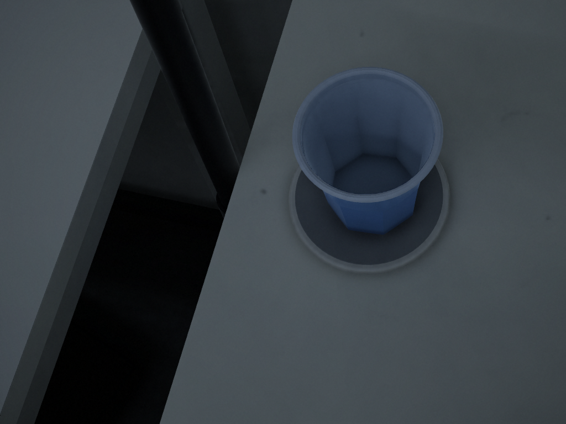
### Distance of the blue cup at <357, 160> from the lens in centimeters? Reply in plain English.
Depth: 52.9 centimetres.

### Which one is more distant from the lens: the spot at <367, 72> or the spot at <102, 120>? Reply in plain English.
The spot at <102, 120>, it's more distant.

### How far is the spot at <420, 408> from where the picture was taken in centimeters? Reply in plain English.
Depth: 48.0 centimetres.

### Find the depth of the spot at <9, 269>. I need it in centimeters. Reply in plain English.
Its depth is about 53.3 centimetres.

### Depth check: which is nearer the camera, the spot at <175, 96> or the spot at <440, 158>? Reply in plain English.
That's the spot at <175, 96>.

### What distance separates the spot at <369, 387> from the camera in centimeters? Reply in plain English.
Somewhere near 48.7 centimetres.

